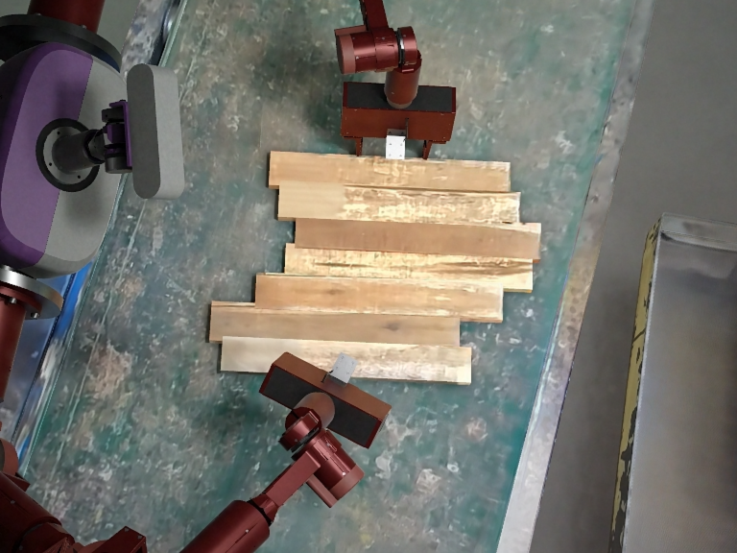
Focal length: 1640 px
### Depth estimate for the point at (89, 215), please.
2.02 m

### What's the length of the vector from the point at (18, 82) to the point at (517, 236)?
0.81 m

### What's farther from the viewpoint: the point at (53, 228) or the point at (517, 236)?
The point at (517, 236)

